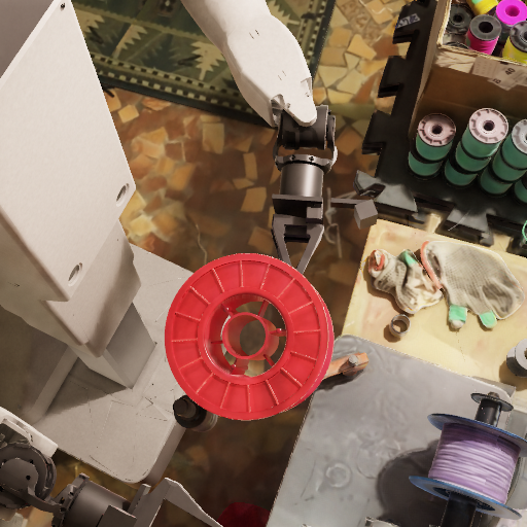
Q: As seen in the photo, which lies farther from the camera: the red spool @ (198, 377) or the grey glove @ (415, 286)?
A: grey glove
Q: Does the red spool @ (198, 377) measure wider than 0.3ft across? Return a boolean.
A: True
